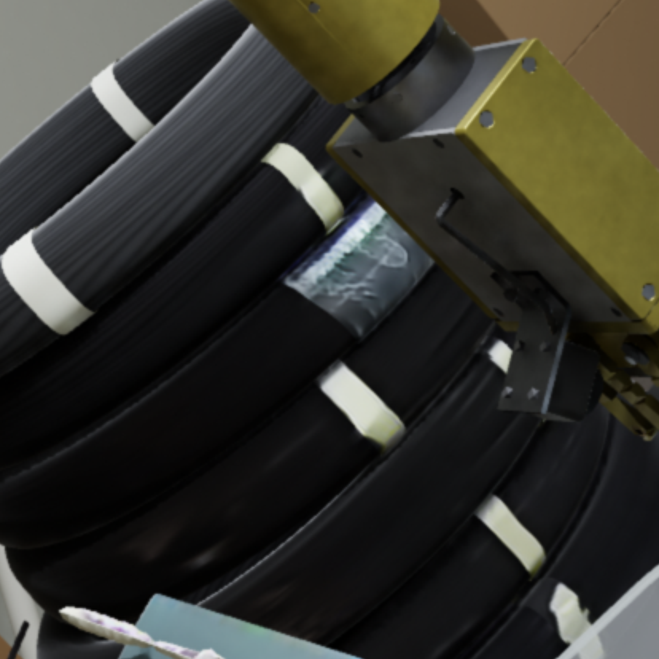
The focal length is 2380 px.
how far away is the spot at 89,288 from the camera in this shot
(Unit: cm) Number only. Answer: 102.6
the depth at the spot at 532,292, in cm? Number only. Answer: 76.1
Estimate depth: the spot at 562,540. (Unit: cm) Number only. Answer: 108.2
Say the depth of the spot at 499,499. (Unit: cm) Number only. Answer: 106.1
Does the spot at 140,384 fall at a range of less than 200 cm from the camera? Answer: yes
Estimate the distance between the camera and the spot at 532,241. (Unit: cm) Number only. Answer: 74.2
